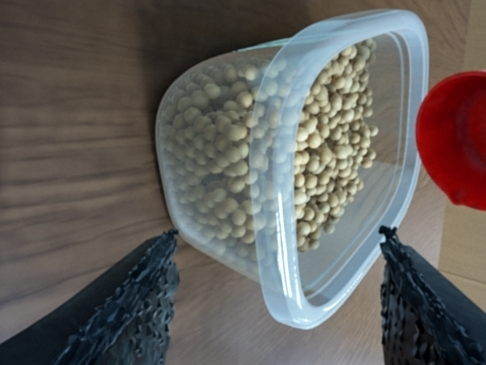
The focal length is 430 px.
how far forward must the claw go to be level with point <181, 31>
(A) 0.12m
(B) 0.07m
(A)
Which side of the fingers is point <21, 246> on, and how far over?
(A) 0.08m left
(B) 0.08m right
(A)
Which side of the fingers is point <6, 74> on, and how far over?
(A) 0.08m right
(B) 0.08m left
(B)
